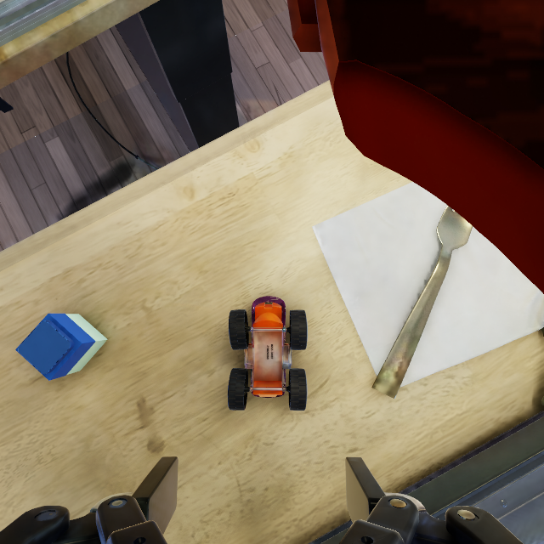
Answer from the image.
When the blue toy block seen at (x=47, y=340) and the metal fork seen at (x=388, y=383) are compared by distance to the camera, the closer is the blue toy block.
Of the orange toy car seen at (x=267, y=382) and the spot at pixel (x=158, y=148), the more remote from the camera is the spot at pixel (x=158, y=148).
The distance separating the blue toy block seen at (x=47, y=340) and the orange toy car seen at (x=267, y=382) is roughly 152 millimetres.
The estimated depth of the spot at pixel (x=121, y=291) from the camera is 281 millimetres.
